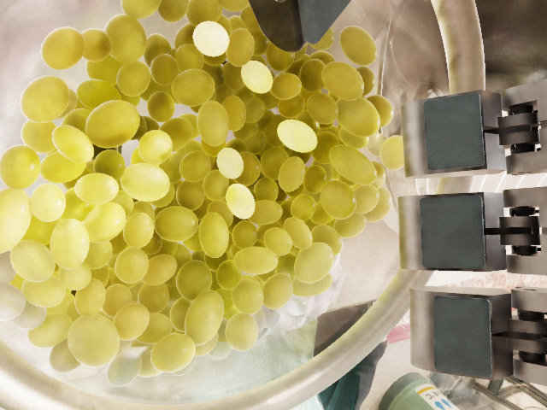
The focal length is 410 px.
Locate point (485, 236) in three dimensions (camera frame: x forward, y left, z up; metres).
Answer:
(0.123, -0.064, -0.009)

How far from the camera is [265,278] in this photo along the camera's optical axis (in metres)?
0.26

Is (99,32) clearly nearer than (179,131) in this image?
Yes

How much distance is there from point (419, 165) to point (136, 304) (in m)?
0.14

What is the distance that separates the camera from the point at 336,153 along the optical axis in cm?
22.9

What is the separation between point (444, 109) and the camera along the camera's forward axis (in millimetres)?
125

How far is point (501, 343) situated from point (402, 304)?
12.9 cm

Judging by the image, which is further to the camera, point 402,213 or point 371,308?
point 371,308

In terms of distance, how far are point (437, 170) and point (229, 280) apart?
12.7 centimetres

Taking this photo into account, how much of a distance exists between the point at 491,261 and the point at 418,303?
0.03 metres

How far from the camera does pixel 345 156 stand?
22.6 cm

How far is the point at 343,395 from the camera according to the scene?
658mm

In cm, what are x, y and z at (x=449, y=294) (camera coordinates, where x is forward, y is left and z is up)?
(12.4, -5.4, -2.7)

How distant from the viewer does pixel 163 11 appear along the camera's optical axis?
0.18m

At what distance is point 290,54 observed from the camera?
0.699ft

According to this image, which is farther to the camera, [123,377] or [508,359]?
[123,377]

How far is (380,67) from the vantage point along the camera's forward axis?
24.3cm
